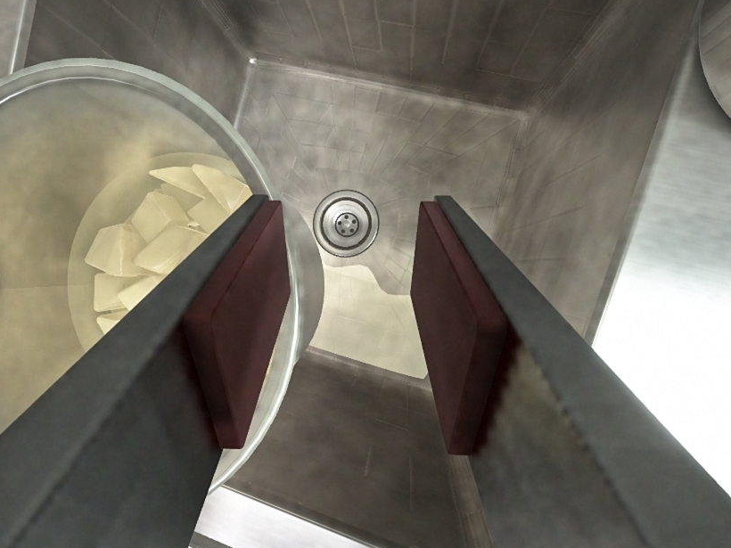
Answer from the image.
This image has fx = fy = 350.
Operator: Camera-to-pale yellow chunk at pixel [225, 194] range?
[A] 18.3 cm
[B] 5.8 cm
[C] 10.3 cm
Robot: [A]
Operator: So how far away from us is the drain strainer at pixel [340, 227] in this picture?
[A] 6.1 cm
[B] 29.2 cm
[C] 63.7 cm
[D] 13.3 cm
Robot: [C]
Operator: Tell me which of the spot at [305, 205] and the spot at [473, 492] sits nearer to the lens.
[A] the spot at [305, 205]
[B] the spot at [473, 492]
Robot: [B]
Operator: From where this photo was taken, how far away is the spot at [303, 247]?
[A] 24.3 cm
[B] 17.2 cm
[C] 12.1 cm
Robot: [B]
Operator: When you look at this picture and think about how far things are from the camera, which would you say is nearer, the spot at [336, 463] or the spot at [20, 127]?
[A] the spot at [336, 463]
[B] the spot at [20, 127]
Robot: [B]
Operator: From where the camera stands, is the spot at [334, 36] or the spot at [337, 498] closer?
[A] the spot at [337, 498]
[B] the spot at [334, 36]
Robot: [A]
